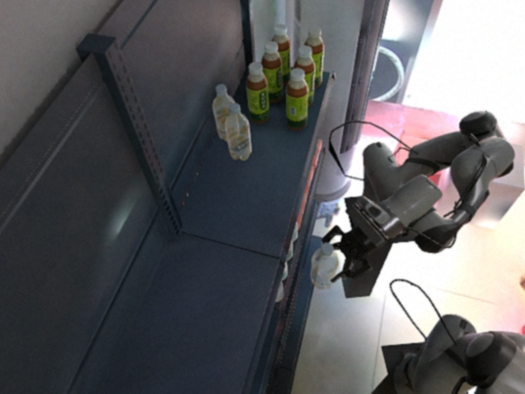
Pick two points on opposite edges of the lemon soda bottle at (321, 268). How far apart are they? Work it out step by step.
Real span ≈ 6.5 cm
Endpoints: (311, 268), (337, 270)
Span in the image = √((337 - 311)² + (270 - 268)²) = 26 px
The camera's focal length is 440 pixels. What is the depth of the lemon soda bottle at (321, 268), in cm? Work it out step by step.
Depth = focal length · real span / span in the image = 440 · 6.5 / 26 = 110.0 cm
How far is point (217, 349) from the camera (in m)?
1.006
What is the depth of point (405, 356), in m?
1.498
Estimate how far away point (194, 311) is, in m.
1.063
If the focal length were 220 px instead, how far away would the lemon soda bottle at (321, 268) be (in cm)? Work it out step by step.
Depth = focal length · real span / span in the image = 220 · 6.5 / 26 = 55.0 cm
